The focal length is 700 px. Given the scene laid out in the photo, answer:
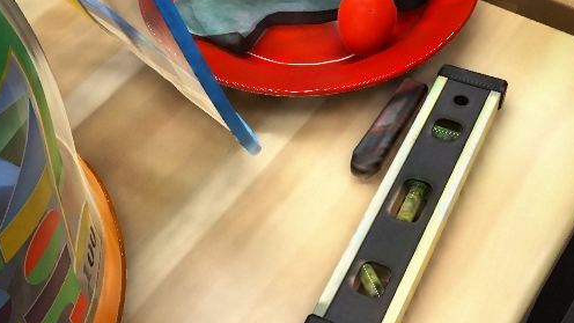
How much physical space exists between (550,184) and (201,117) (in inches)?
9.11

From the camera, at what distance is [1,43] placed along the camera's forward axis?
0.757 feet

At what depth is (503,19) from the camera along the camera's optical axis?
519 mm

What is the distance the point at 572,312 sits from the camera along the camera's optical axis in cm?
143.0

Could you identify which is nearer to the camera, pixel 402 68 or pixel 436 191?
pixel 436 191

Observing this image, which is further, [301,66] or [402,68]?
[301,66]

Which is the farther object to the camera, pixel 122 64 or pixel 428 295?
pixel 122 64

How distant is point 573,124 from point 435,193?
0.117 m

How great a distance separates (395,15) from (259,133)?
0.409 feet

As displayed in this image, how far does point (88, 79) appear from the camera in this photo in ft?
1.692

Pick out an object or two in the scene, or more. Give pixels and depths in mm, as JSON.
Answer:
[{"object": "dark bar", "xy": [397, 116], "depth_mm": 458}, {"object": "red toy fruit", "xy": [363, 10], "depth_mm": 475}]

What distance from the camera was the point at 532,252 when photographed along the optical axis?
403 millimetres

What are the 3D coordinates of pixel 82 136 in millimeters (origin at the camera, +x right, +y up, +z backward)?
(-139, 17, -484)

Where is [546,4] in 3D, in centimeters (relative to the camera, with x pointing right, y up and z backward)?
(19.8, 12.0, -53.5)

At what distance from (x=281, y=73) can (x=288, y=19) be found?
6.5 cm

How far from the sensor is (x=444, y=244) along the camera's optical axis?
411 mm

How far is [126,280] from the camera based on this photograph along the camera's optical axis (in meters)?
0.414

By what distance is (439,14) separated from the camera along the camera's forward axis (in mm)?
493
